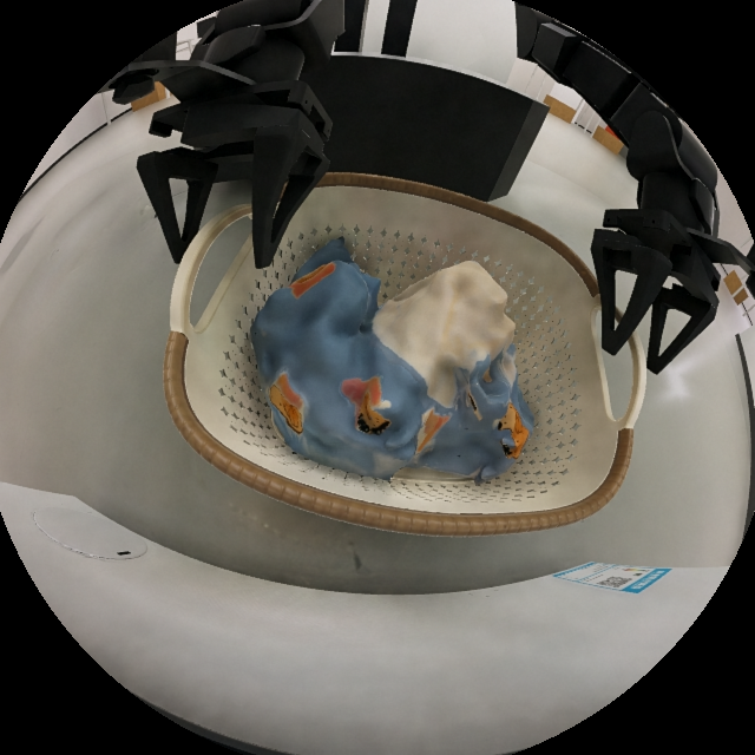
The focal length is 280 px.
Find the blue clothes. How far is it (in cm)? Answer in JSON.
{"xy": [313, 373], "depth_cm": 18.4}
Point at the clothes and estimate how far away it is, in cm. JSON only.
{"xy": [465, 321], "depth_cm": 17.6}
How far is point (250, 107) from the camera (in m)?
0.075
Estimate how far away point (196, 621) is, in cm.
7.8
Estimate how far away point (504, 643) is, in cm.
8.7
